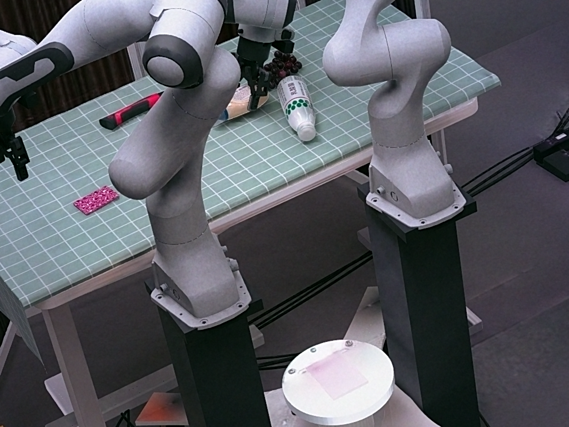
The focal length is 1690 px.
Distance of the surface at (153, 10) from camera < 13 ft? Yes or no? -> yes
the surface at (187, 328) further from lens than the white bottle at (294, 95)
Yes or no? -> no
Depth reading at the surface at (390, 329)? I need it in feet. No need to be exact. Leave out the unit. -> 12
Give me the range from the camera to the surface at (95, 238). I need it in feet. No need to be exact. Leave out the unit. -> 12
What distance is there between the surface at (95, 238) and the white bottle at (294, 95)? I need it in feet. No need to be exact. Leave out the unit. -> 2
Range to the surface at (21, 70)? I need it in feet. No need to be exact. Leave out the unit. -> 10
